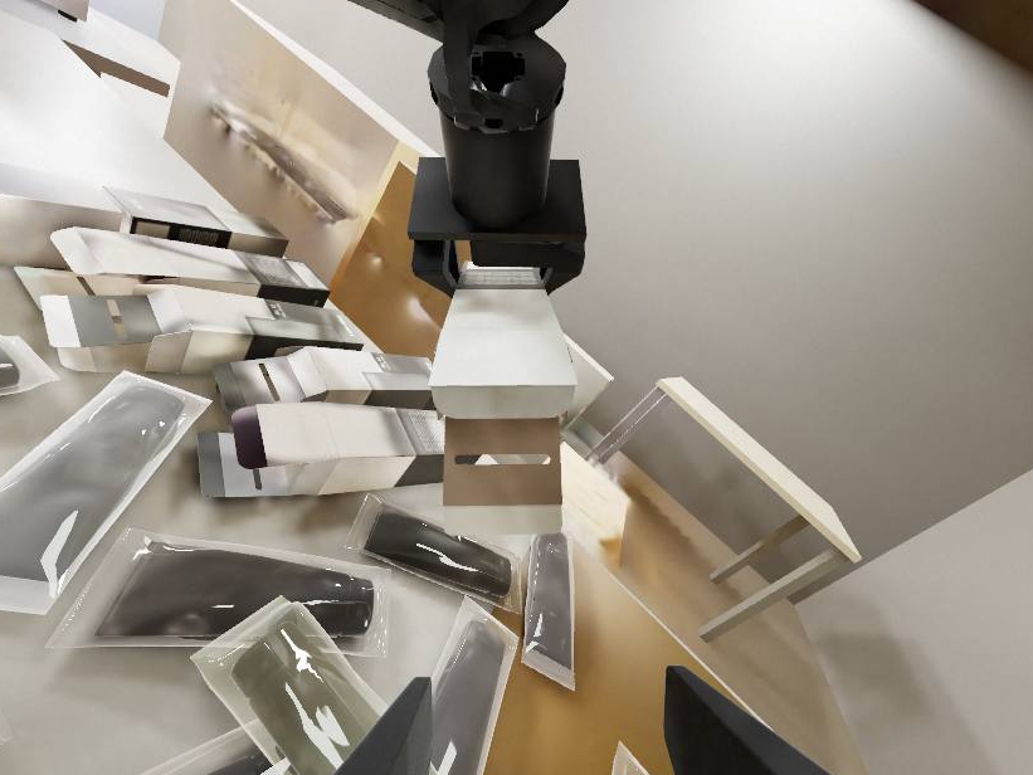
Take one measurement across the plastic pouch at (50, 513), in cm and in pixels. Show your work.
True span ≈ 6.5 cm
Opposite edges: (12, 467), (86, 555)
Span in pixels = sqrt((86 - 12)^2 + (555 - 467)^2) = 115 px
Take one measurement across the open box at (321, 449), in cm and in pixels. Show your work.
True span ≈ 7.9 cm
Opposite edges: (320, 401), (322, 494)
Span in pixels = sqrt((322 - 320)^2 + (494 - 401)^2) = 93 px
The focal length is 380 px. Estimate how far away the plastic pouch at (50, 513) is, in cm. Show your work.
Distance from the camera = focal length * true span / span in pixels = 380 * 6.5 / 115 = 21.5 cm
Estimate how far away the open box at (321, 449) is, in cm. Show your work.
Distance from the camera = focal length * true span / span in pixels = 380 * 7.9 / 93 = 32.3 cm
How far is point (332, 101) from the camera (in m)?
1.437
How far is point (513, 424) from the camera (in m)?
0.204
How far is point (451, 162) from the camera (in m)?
0.197
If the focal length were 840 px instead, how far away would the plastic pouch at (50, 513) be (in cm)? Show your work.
Distance from the camera = focal length * true span / span in pixels = 840 * 6.5 / 115 = 47.5 cm
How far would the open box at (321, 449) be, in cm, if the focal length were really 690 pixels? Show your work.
Distance from the camera = focal length * true span / span in pixels = 690 * 7.9 / 93 = 58.6 cm
